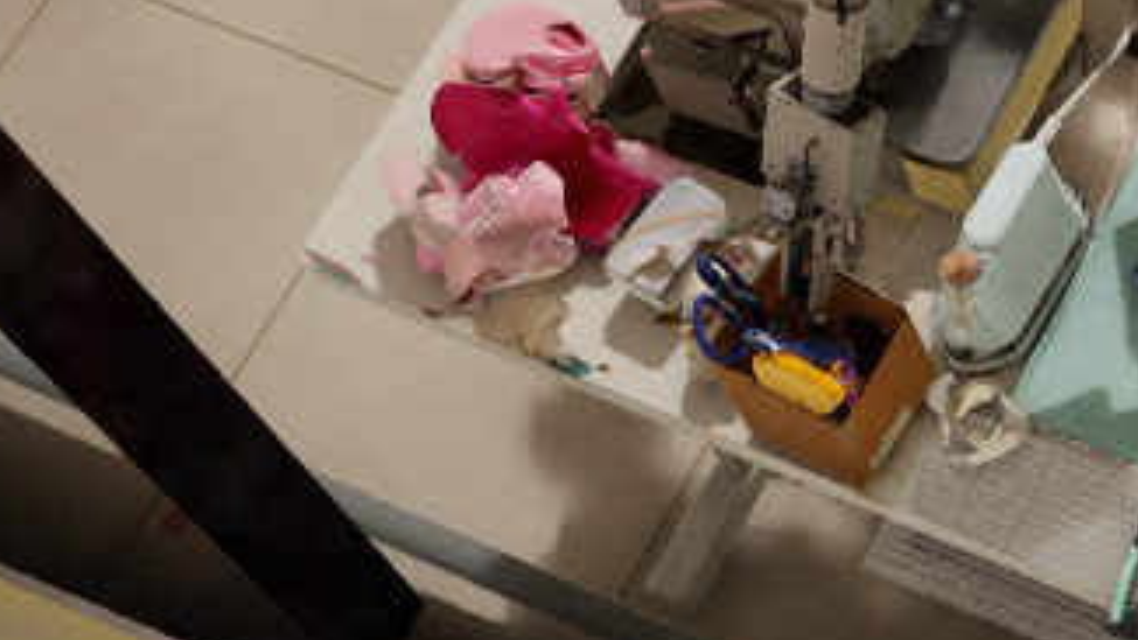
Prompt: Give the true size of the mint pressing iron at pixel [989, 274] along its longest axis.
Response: About 17cm

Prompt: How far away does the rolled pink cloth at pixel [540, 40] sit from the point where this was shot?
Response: About 260cm

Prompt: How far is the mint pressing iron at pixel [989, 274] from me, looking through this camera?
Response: About 240cm

